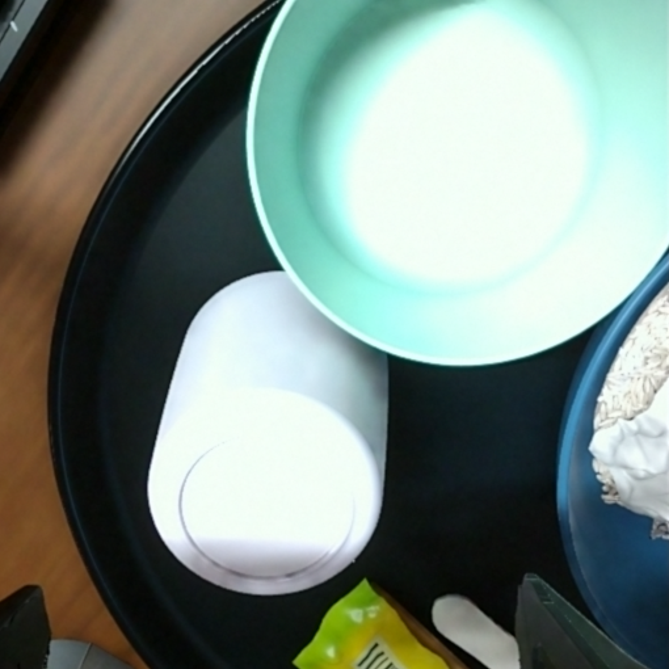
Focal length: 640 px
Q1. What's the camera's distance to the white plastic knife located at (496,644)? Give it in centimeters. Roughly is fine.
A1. About 27 cm from the camera.

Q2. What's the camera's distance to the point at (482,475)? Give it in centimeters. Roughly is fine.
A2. About 25 cm from the camera.

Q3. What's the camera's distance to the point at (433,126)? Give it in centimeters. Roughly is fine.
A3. About 21 cm from the camera.

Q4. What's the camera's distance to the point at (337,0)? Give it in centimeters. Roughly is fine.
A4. About 17 cm from the camera.

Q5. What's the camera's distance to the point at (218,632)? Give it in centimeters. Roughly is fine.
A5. About 27 cm from the camera.

